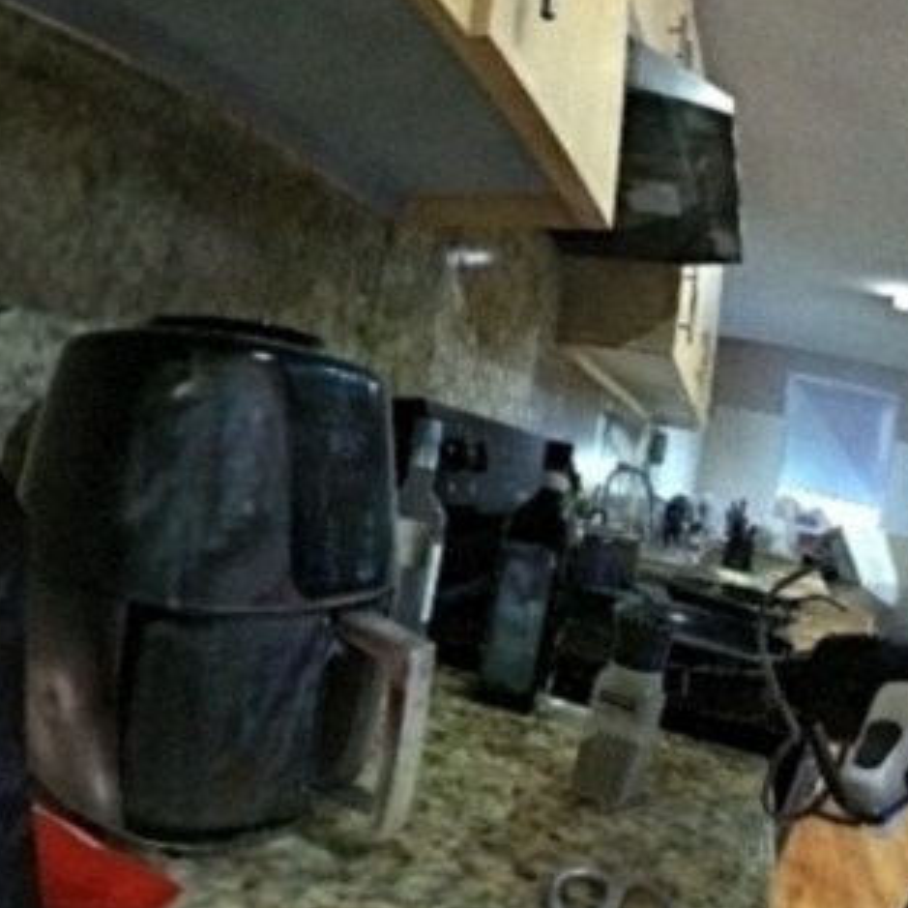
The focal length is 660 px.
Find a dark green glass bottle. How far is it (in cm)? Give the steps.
Location: (512, 671)
Opposite edges: (507, 713), (556, 467)
Size in pixels = sqrt((556 - 507)^2 + (713 - 467)^2) = 251 px
Actual size ≈ 28.0 cm
Depth = focal length * actual size / size in pixels = 660 * 28.0 / 251 = 73.6 cm
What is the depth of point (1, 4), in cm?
31.7
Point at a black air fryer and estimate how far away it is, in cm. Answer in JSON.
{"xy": [195, 512], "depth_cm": 34.6}
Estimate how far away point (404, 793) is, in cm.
40.1
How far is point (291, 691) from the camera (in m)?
0.38
